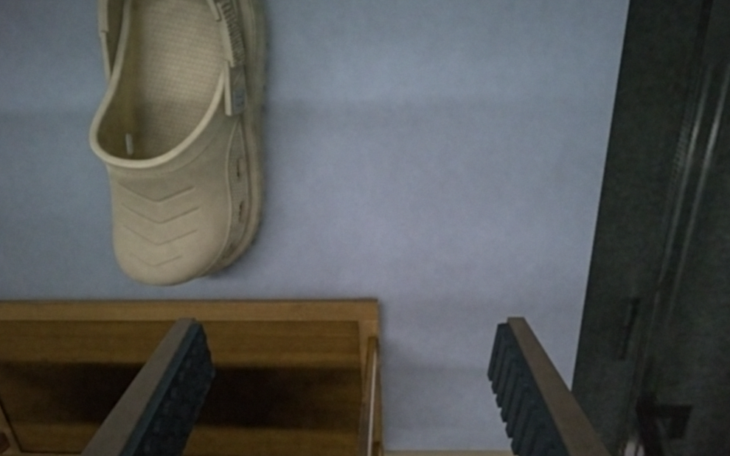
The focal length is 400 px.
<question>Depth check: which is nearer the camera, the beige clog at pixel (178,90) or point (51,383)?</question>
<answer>the beige clog at pixel (178,90)</answer>
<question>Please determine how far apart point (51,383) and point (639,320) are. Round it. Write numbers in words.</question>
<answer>one hundred twenty-six centimetres</answer>
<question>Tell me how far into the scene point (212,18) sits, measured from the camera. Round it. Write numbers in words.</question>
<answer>twenty-eight centimetres</answer>
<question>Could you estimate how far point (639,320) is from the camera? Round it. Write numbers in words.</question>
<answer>one hundred eight centimetres</answer>
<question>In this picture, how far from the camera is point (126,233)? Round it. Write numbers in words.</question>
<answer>thirty-two centimetres</answer>
